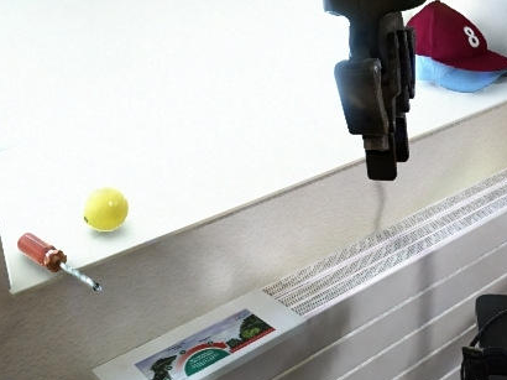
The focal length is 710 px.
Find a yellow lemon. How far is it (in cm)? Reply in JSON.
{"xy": [105, 201], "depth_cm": 100.4}
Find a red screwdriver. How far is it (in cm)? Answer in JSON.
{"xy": [37, 244], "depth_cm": 95.0}
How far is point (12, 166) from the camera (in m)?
1.30
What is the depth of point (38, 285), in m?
0.91
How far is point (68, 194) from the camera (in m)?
1.17
